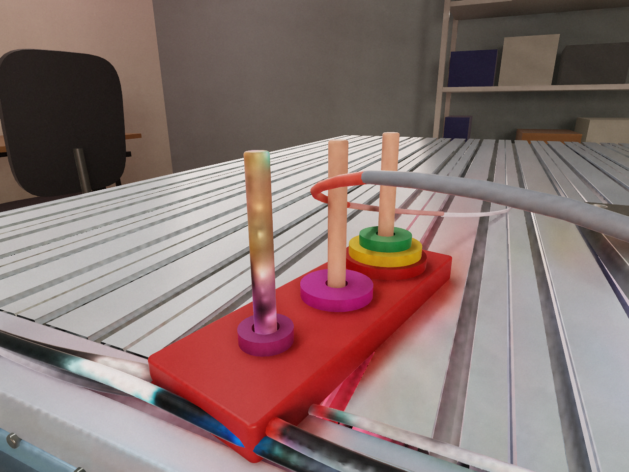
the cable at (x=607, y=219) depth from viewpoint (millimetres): 59
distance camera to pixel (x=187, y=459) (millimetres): 125
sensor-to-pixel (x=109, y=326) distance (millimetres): 200
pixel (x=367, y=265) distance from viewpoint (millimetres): 218
